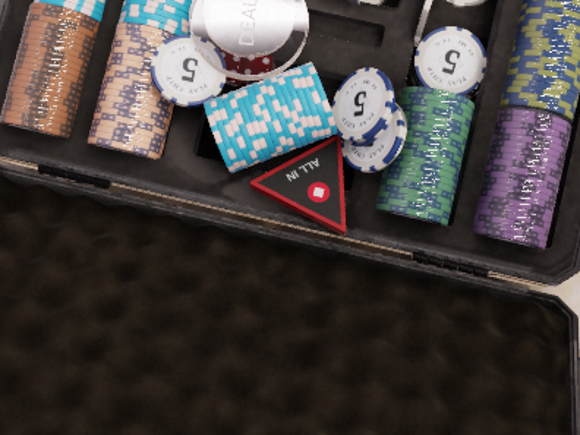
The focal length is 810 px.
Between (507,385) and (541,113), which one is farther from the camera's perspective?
(541,113)

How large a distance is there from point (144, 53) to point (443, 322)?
20.6 cm

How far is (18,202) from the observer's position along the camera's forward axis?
431mm

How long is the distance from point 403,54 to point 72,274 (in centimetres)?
20.5

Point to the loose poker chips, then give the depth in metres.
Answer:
(358, 97), 0.422 metres

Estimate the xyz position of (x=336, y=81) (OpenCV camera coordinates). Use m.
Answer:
(0.025, -0.075, 0.444)

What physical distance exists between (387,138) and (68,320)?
0.18 m

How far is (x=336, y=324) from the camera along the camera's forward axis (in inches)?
15.59

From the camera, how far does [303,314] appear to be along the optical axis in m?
0.40

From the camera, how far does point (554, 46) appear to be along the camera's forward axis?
411mm

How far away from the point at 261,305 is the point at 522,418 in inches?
5.27

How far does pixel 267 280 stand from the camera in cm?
41.1

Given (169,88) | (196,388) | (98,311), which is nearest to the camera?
(196,388)

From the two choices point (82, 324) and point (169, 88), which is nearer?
point (82, 324)

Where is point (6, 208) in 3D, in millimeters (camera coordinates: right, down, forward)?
(-149, -5, 430)

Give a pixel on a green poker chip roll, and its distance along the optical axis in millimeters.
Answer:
(437,158), 411 millimeters

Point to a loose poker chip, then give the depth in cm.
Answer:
(195, 76), 42.4 cm

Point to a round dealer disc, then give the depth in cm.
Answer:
(233, 28), 42.6 cm

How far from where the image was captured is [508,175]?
41.0 centimetres

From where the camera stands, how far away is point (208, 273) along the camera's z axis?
0.41 metres

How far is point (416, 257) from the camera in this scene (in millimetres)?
419

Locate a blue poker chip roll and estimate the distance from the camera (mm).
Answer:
[251,131], 405 mm
